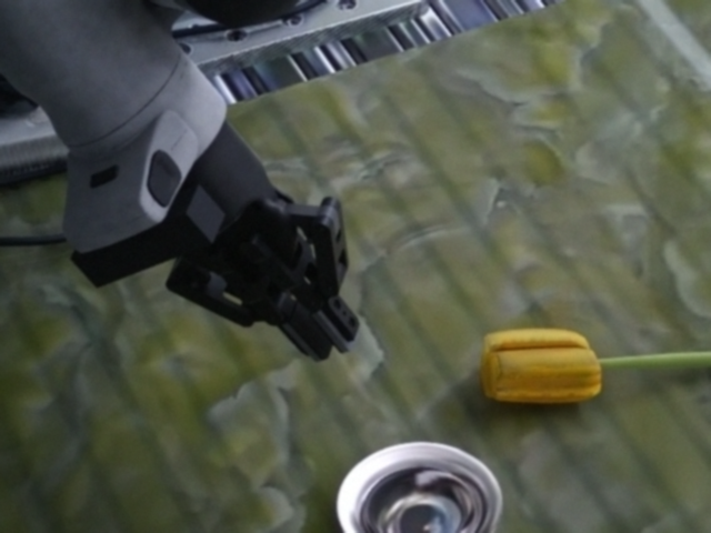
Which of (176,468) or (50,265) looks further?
(50,265)

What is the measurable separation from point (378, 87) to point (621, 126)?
0.600 feet

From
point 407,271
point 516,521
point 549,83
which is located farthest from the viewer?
point 549,83

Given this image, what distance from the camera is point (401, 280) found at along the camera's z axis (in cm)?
181.2

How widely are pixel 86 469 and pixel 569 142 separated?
1.478 feet

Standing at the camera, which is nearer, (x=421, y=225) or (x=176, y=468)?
(x=176, y=468)

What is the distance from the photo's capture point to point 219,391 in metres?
1.739

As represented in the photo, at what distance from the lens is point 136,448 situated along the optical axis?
1704 mm

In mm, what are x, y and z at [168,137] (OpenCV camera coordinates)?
(-106, -73, 1503)

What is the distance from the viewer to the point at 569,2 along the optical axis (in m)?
2.030

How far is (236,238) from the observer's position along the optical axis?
158.1cm

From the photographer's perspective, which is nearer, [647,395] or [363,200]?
[647,395]

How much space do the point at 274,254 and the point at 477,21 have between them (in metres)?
0.494

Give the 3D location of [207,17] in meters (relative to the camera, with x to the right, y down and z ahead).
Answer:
(-0.081, -0.136, 1.448)

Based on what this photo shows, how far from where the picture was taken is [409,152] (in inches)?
75.10

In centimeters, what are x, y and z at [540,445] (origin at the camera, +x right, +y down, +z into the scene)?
(11.9, 11.5, 169.8)

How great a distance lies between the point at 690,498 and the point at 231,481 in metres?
0.290

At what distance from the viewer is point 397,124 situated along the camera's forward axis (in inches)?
75.99

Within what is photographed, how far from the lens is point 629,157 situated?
189.9 centimetres

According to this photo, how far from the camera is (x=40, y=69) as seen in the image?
148.1cm

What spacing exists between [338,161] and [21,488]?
1.206 ft

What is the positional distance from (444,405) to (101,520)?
237mm

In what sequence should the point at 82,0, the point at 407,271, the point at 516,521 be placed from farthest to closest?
1. the point at 407,271
2. the point at 516,521
3. the point at 82,0
